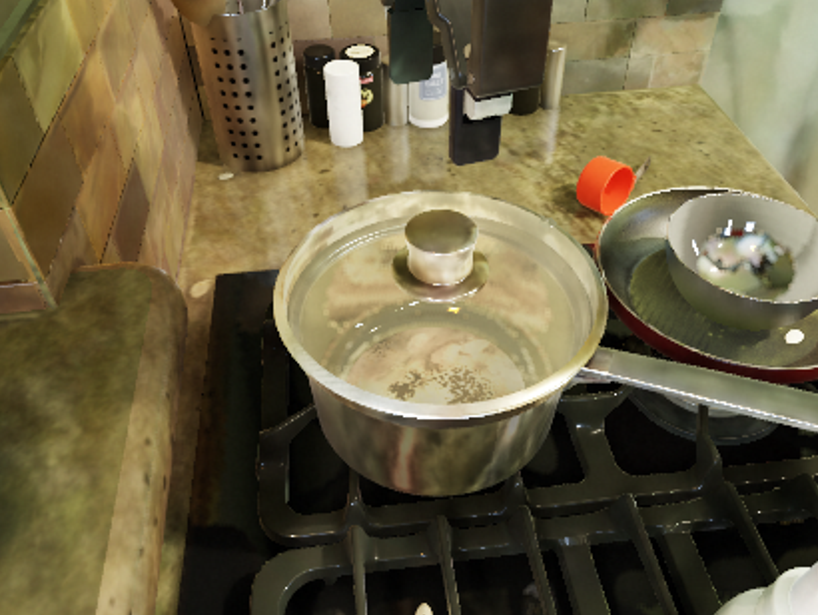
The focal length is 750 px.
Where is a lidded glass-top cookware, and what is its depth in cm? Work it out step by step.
Position in the image: (445, 330)
Edges: (273, 309), (608, 309)
Apparent span = 608 − 273 = 335 px
Actual span ≈ 18.7 cm
Distance = focal length × actual span / apparent span = 750 × 18.7 / 335 = 41.9 cm
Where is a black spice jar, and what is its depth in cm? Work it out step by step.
Position in the image: (372, 100)
Edges: (356, 44), (383, 124)
Apparent span = √((383 − 356)² + (124 − 44)²) = 84 px
Actual span ≈ 9.6 cm
Distance = focal length × actual span / apparent span = 750 × 9.6 / 84 = 85.7 cm
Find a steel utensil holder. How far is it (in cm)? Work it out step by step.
Position in the image: (264, 102)
Edges: (203, 80), (294, 69)
Apparent span = √((294 − 203)² + (80 − 69)²) = 92 px
Actual span ≈ 9.3 cm
Distance = focal length × actual span / apparent span = 750 × 9.3 / 92 = 75.8 cm
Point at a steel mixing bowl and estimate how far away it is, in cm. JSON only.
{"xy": [781, 248], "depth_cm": 57.2}
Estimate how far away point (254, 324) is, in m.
0.636
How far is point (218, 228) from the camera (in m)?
0.746
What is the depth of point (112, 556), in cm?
30.3
